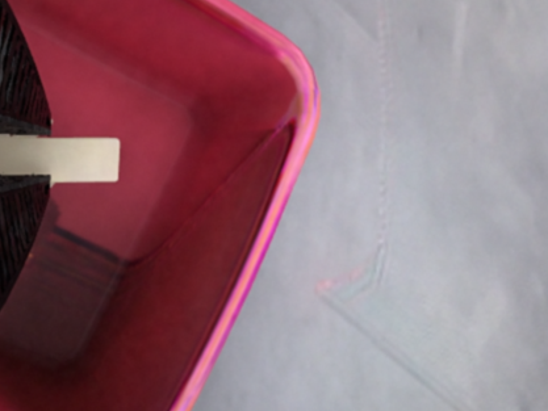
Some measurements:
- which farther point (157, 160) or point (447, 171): point (447, 171)
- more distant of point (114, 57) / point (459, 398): point (459, 398)
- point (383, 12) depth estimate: 296 millimeters
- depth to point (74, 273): 258 millimeters
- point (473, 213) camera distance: 315 millimeters
